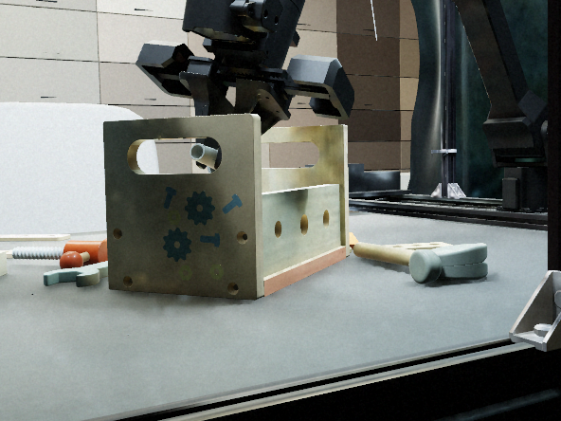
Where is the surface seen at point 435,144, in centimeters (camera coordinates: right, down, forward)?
(31.5, -13.4, 131.3)

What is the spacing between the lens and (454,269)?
19.05 inches

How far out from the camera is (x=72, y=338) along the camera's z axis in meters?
0.36

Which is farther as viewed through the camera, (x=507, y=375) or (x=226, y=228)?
(x=226, y=228)

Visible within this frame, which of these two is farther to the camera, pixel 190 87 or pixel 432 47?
pixel 432 47

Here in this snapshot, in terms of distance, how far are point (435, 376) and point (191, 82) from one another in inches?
14.41

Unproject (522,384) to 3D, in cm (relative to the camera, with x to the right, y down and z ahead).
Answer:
(9.7, 7.0, 26.0)

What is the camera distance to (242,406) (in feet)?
0.67

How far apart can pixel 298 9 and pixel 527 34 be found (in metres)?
0.66

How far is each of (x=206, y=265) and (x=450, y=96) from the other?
87.6 centimetres

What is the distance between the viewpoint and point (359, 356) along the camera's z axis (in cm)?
31.4

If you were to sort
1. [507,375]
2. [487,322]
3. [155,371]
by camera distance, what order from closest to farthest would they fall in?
[507,375] → [155,371] → [487,322]

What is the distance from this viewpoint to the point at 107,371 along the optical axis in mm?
302

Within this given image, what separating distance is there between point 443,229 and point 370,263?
0.28 meters

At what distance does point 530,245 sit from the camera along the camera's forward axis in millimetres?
685

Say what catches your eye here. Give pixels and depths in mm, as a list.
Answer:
- wooden toolbox (251, 241): 441 mm
- grey wrench (92, 278): 512 mm
- hammer (454, 265): 484 mm

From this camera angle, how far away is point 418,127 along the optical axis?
4.682ft

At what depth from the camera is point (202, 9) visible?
1.590 ft
